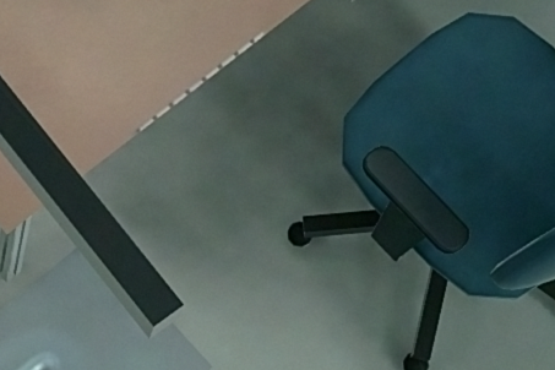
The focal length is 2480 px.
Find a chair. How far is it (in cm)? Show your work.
Pixel: (506, 118)
Endpoints: (434, 32), (434, 341)
Apparent size = 341 - 32 = 309 px
Actual size ≈ 64.0 cm
Distance = focal length · actual size / apparent size = 2480 · 64.0 / 309 = 513.7 cm
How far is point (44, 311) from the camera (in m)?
4.998
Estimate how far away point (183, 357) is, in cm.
498.5
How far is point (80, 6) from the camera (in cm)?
447.9
